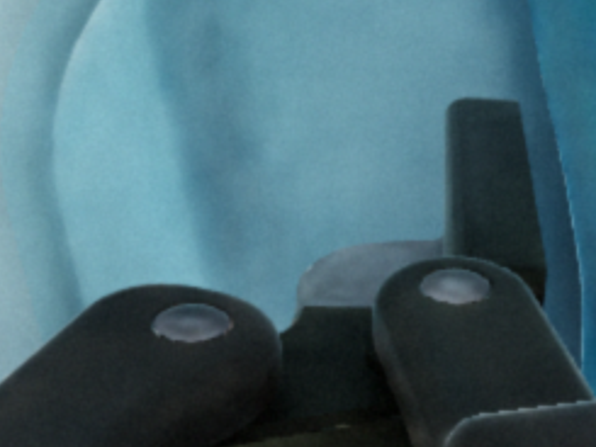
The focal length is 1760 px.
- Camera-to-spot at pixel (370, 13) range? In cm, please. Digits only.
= 19.9
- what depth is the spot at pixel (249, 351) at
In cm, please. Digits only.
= 11.7
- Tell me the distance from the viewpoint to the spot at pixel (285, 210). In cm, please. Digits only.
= 20.9
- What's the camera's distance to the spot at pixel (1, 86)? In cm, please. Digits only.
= 14.4
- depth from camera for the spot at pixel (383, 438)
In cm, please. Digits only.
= 12.1
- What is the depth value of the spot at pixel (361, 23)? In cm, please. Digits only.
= 20.0
